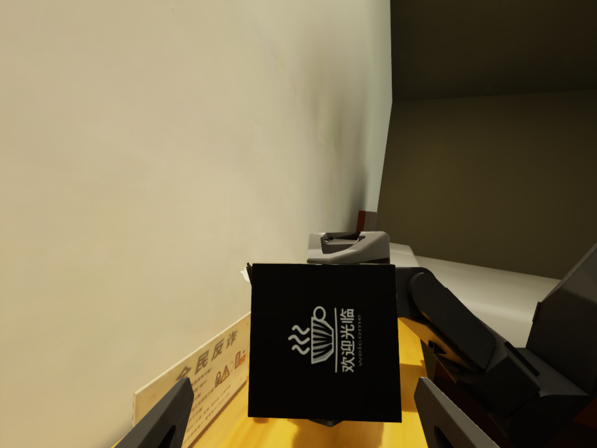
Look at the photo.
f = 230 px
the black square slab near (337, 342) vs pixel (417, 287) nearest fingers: black square slab near (337, 342)
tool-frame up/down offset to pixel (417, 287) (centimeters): down 7
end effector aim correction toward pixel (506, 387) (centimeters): right 26, down 20
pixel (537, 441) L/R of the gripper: right
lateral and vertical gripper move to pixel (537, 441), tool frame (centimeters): right 32, down 29
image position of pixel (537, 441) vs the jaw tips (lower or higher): lower
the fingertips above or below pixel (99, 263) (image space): below
